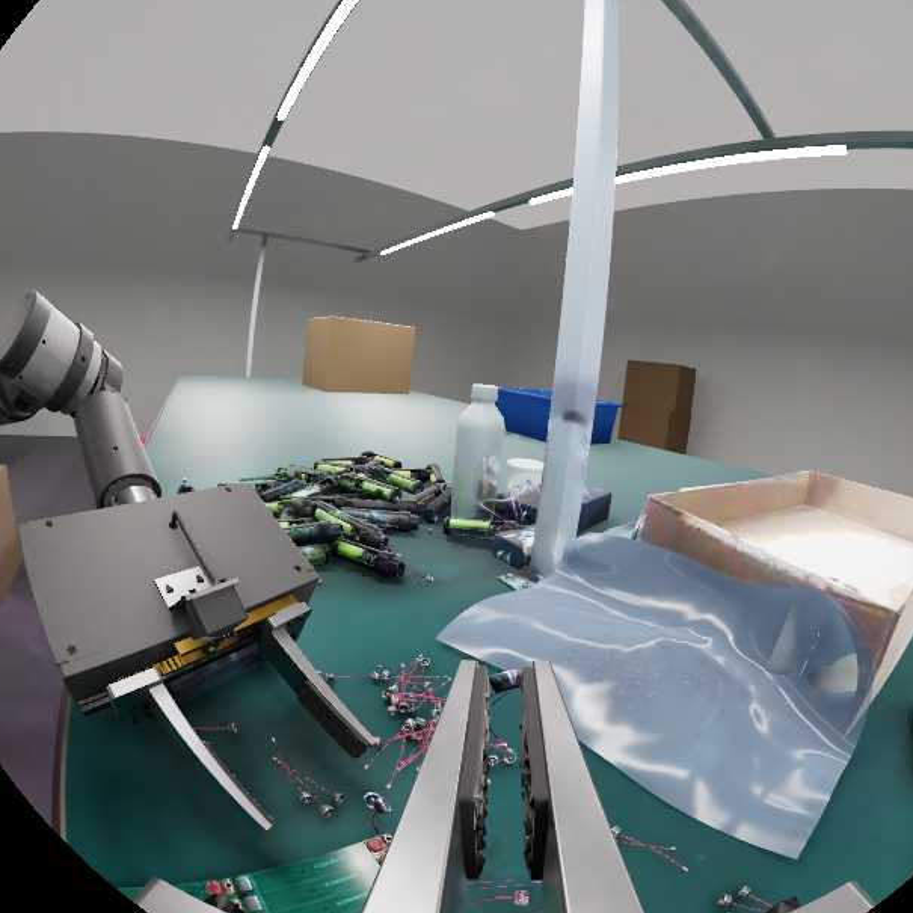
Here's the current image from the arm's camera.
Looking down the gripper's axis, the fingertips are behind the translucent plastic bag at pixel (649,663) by 19 cm.
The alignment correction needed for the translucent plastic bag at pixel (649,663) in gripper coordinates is 10 cm to the right and 10 cm down.
